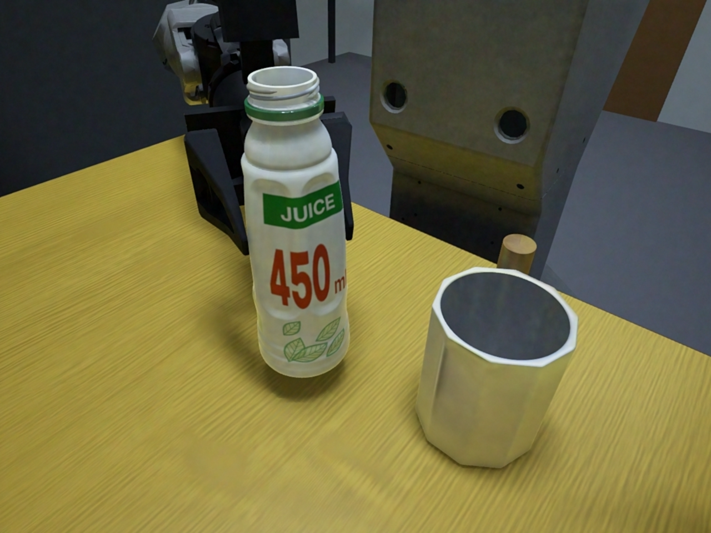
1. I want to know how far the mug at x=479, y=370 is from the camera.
~10.2 inches
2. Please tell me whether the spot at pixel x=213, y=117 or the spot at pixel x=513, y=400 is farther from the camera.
the spot at pixel x=213, y=117
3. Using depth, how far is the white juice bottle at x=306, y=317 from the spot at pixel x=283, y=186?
~3.5 inches
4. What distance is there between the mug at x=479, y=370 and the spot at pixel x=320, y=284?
~4.1 inches
